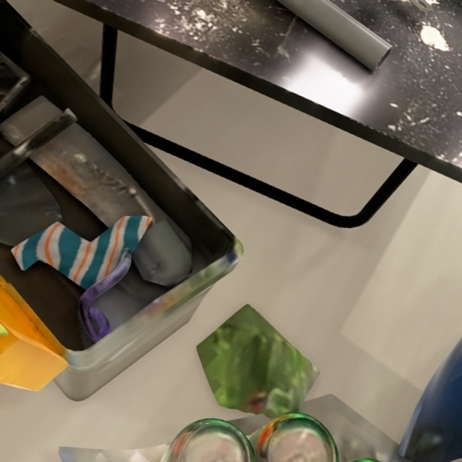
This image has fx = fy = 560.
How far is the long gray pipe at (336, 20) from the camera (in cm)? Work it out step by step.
Actual size ≈ 2.7 cm
Edge pixels: (326, 36), (344, 11)
Apparent size = √((344 - 326)² + (36 - 11)²) = 31 px
Distance = focal length × actual size / apparent size = 560 × 2.7 / 31 = 48.8 cm
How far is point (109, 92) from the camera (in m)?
0.66
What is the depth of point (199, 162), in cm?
70.9
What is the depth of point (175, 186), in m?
0.50
